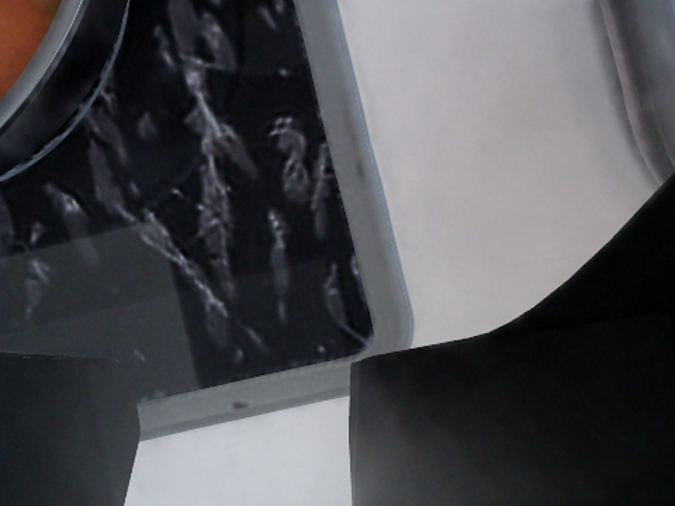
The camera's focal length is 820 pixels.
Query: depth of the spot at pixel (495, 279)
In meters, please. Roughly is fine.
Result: 0.16 meters
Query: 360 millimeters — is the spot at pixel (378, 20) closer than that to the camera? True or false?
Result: True
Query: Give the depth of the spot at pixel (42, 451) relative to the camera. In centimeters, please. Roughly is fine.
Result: 7 centimeters
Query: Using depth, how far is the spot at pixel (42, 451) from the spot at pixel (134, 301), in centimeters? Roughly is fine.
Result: 10 centimeters
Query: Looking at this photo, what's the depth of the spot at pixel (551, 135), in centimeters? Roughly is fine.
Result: 16 centimeters
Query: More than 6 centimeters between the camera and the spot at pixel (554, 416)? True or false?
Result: False
